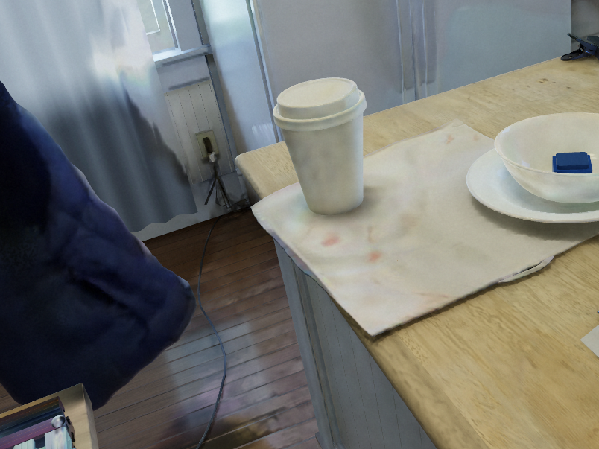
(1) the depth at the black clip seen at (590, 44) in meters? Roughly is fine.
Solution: 0.9
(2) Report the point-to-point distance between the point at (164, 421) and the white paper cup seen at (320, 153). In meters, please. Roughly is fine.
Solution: 1.3
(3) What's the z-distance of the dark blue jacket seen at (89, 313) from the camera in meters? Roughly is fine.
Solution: 0.7
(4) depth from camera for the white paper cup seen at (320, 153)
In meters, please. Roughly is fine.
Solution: 0.6
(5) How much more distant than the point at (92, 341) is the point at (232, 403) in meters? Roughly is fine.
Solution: 1.0
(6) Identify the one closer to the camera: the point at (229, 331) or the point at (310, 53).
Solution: point at (310, 53)
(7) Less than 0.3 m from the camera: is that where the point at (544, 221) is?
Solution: no
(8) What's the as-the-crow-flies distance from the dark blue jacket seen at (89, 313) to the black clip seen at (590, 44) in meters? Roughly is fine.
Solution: 0.7
